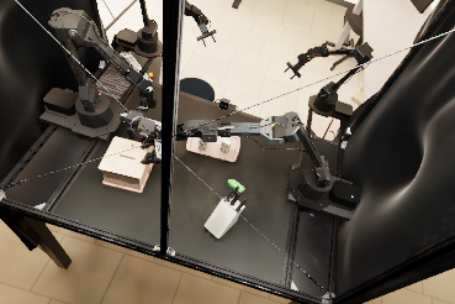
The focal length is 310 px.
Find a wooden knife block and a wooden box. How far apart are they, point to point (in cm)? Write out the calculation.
Wooden knife block: at (222, 211), depth: about 108.3 cm
Wooden box: at (132, 179), depth: about 111.1 cm
Difference across the image: about 33.9 cm
Depth difference = 111.1 - 108.3 = 2.8 cm
Total distance = sqrt(difference across the image^2 + depth difference^2) = sqrt(33.9^2 + 2.8^2) = 34.0 cm
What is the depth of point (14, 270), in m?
1.604
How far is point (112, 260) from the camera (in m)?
1.730
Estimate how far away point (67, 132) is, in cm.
125.2
